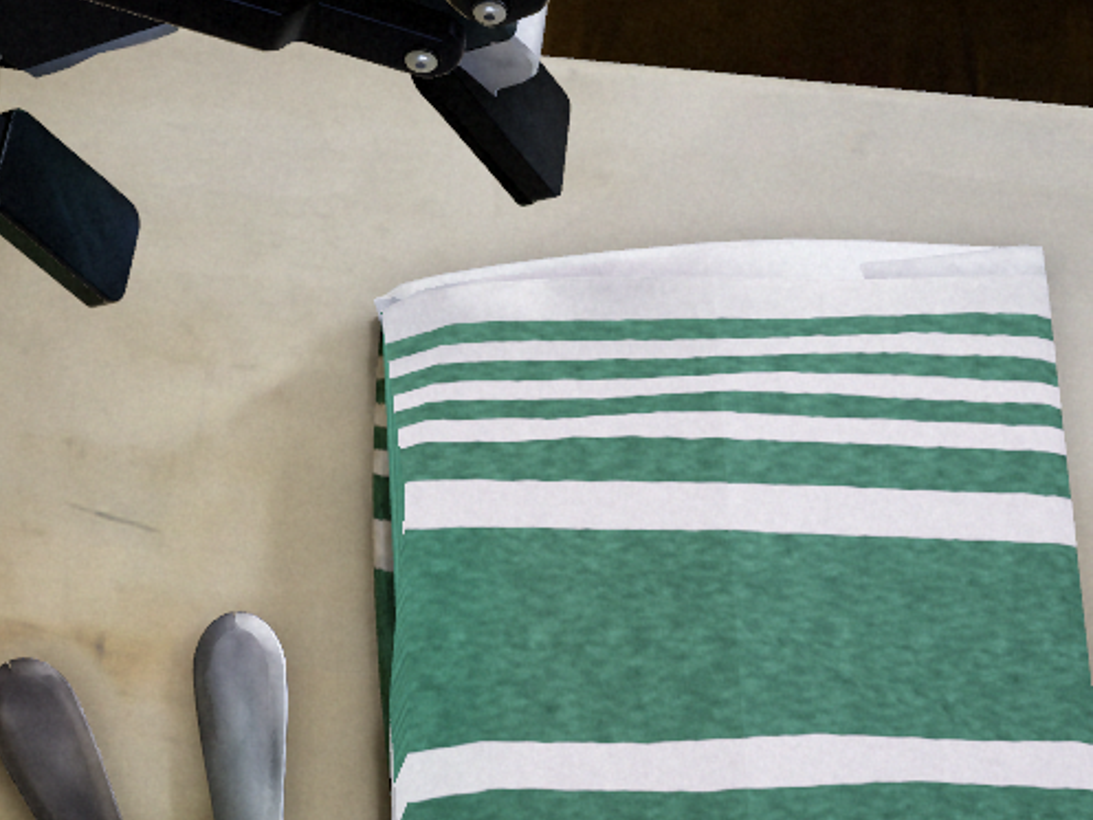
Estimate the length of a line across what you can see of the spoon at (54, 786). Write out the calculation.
True span ≈ 2.0 cm
Edge pixels: (24, 800), (105, 765)
Span in the image = sqrt((105 - 24)^2 + (800 - 765)^2) = 88 px
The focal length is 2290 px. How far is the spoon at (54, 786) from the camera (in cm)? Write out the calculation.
Depth = focal length * true span / span in the image = 2290 * 2.0 / 88 = 52.0 cm
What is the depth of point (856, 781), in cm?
51.5
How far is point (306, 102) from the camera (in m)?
0.584
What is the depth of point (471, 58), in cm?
34.9
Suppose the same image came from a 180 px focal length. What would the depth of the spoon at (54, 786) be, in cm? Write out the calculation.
Depth = focal length * true span / span in the image = 180 * 2.0 / 88 = 4.1 cm
